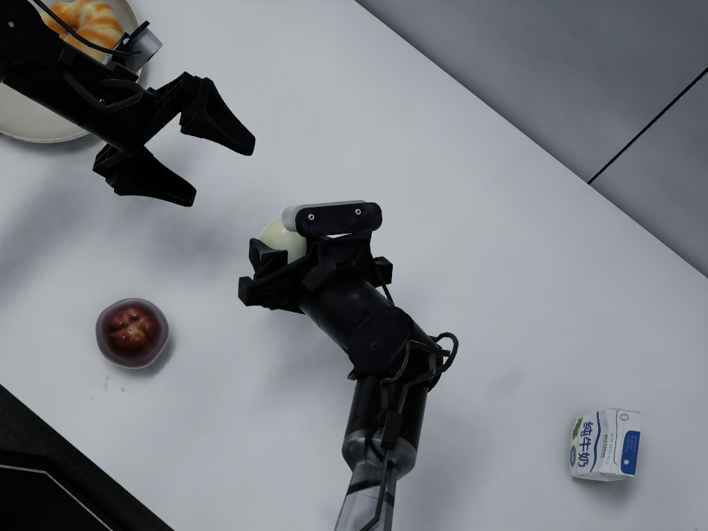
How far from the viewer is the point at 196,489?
1284 millimetres

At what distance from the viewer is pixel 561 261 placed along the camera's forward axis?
1362 mm

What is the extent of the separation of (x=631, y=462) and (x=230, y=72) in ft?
1.961

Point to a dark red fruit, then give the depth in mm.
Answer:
(128, 321), 1238 mm

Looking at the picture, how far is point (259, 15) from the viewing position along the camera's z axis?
1396 mm

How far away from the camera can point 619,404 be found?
4.375 ft

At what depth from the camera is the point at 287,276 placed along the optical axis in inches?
43.09

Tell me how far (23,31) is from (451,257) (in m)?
0.540

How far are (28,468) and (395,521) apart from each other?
2.532 ft

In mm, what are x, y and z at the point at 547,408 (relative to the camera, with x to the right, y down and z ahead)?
(206, 153, 1327)

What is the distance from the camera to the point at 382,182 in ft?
4.481

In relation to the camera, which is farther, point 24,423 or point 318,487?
point 24,423

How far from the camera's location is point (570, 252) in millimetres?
1365

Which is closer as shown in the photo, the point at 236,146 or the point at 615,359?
the point at 236,146

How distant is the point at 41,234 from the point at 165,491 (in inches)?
11.90

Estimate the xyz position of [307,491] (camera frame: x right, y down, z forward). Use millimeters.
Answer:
(-48, 234, 1291)

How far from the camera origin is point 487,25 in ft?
4.094

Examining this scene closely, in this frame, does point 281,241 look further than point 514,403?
No
